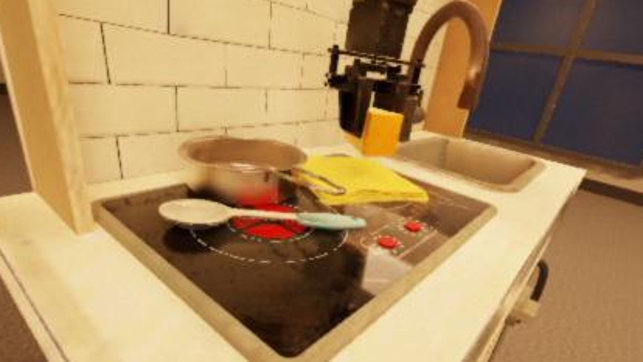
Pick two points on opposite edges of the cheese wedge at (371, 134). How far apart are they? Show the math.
Physical size ~ 4.3 cm
Edges: (367, 156), (378, 108)
Apparent size = sqrt((378 - 367)**2 + (156 - 108)**2) = 49 px
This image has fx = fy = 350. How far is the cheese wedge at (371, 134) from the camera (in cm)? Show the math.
Distance from the camera = focal length * physical size / apparent size = 350 * 4.3 / 49 = 30.7 cm
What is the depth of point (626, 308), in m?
1.39
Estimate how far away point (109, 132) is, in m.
0.26
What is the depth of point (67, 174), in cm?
18.6
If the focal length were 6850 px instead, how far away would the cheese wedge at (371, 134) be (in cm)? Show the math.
Distance from the camera = focal length * physical size / apparent size = 6850 * 4.3 / 49 = 601.1 cm
